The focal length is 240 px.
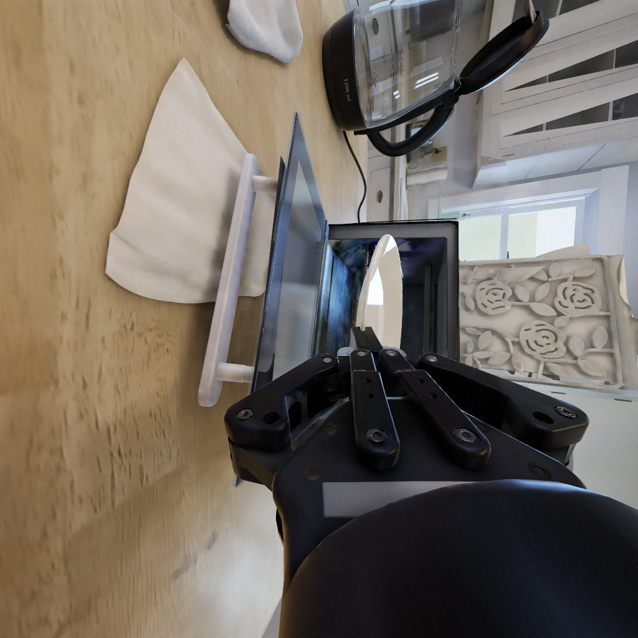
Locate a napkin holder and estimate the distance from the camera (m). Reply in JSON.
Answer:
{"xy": [577, 351], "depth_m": 0.271}

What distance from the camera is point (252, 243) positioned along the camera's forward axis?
231mm

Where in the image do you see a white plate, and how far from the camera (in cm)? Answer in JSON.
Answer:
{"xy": [385, 303], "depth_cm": 27.8}

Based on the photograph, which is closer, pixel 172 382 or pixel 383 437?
pixel 383 437

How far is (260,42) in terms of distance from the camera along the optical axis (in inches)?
9.21

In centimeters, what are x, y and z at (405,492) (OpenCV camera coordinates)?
(2.2, 4.3, 5.9)

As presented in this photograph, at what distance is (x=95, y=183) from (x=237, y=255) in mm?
82

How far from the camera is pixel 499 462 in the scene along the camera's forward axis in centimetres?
6.7

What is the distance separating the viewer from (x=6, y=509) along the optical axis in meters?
0.106

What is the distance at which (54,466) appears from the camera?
119 millimetres

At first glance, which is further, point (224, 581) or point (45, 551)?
point (224, 581)

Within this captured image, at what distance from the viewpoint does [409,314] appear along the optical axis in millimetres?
496

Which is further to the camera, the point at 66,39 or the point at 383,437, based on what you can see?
the point at 66,39

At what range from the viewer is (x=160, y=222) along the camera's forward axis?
0.151m

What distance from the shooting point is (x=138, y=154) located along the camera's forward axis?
149 millimetres

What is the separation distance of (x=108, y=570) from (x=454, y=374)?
0.226 meters

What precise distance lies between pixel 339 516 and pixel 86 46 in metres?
0.238

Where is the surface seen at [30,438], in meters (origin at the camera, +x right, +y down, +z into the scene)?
(-0.135, 0.056, 0.111)

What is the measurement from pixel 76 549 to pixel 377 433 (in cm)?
18.2

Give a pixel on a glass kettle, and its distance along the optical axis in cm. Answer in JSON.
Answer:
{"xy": [394, 57], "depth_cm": 35.5}
